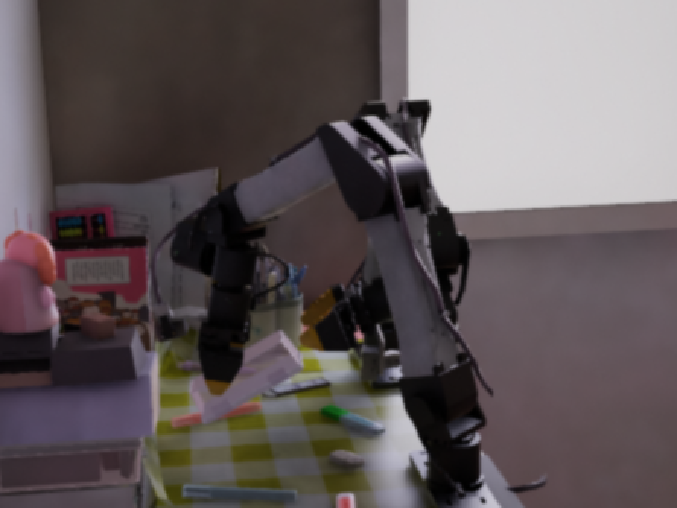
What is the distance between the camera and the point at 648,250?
7.280ft

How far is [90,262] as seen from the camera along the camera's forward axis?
5.558 ft

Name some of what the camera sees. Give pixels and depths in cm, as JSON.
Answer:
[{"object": "pink figurine", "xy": [15, 289], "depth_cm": 108.3}, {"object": "storage box lid", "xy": [63, 444], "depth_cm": 113.8}, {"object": "grey box", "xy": [75, 349], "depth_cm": 111.5}, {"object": "plastic storage box", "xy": [285, 359], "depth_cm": 151.3}]

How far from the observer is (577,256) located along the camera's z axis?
220.0cm

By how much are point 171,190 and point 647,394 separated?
3.501ft

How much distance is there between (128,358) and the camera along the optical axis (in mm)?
1123

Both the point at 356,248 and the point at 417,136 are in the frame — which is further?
the point at 356,248

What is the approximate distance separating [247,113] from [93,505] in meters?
1.034

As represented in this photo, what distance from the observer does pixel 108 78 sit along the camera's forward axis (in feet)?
6.521

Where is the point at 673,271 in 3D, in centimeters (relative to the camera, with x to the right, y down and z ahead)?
(65.5, 3.5, 223.7)

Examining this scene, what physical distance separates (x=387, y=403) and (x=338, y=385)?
0.108 m

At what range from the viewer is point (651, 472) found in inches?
91.83

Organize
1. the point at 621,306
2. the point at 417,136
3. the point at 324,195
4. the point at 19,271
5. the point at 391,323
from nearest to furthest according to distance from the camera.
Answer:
the point at 19,271 → the point at 417,136 → the point at 391,323 → the point at 324,195 → the point at 621,306

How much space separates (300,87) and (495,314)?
0.587 meters

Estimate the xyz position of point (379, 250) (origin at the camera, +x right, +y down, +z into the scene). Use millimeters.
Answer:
(48, -4, 1323)

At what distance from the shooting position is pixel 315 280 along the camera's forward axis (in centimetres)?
213.2

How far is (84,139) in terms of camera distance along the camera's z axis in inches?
78.94

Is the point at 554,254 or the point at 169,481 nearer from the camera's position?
the point at 169,481
